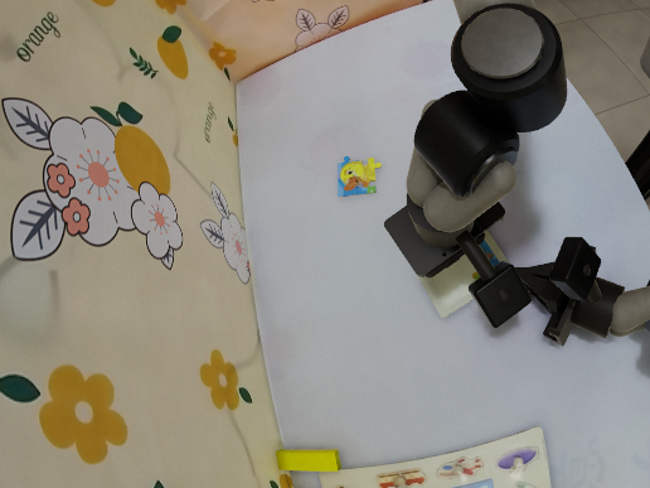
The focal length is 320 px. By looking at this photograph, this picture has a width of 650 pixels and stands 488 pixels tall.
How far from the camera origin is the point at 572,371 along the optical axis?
0.957ft

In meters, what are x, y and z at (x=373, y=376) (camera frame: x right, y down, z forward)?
(0.060, 0.169, 0.388)

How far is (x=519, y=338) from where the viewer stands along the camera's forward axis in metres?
0.33

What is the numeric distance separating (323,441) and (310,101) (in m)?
0.56

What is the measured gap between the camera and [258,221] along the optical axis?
52.1cm

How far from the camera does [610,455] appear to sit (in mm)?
232

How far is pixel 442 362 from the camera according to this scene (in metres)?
0.36

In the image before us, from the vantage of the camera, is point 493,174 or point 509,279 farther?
point 509,279

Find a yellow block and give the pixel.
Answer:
(318, 458)

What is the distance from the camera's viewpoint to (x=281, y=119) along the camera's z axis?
1.866 feet

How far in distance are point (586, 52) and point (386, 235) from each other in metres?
1.64

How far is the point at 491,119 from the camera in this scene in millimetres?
165

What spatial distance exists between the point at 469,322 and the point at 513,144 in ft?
0.84

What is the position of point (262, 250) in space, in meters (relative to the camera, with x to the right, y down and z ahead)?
(-0.098, 0.010, 0.503)

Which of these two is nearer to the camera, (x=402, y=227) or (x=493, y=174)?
(x=493, y=174)

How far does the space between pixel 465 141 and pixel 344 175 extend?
320 millimetres

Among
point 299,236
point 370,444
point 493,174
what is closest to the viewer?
point 493,174

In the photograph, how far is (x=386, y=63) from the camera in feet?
1.70
